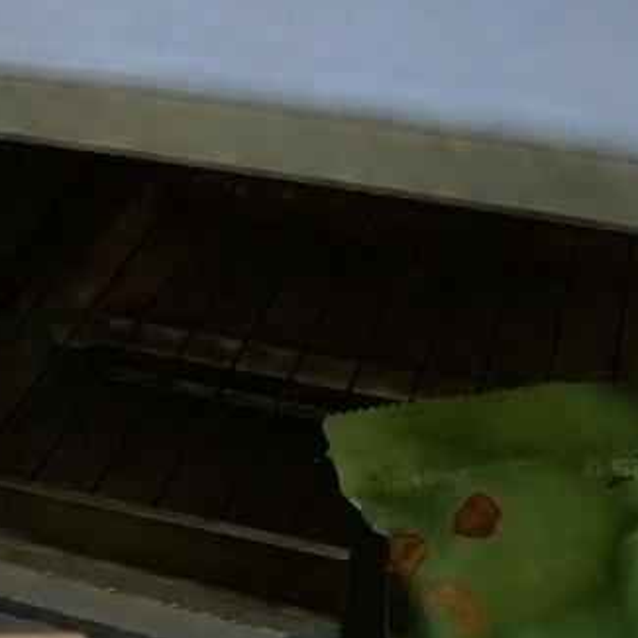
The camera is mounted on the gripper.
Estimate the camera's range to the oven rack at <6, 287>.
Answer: ~0.304 meters
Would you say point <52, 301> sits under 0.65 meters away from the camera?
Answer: yes
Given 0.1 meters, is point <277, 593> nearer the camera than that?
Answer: no
